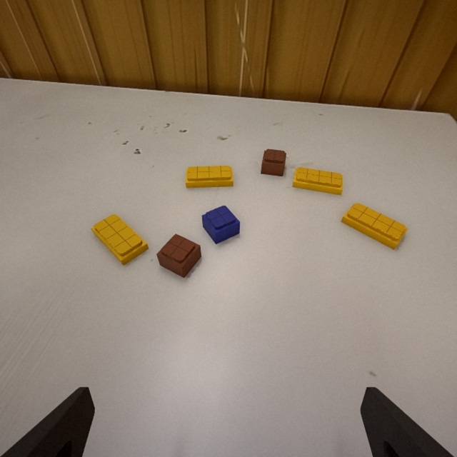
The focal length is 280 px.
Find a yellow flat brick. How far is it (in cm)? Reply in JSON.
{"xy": [221, 173], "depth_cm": 37.3}
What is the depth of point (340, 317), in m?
0.25
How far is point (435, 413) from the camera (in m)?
0.20
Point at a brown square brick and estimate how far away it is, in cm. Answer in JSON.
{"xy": [176, 248], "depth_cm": 27.5}
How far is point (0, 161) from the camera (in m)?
0.41
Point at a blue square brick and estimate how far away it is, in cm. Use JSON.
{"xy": [219, 218], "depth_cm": 30.3}
